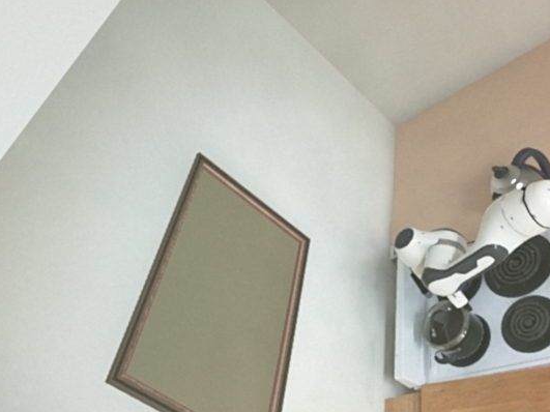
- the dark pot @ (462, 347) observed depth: 1.84 meters
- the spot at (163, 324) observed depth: 1.49 meters
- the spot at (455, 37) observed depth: 2.61 meters
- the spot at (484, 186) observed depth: 2.30 meters
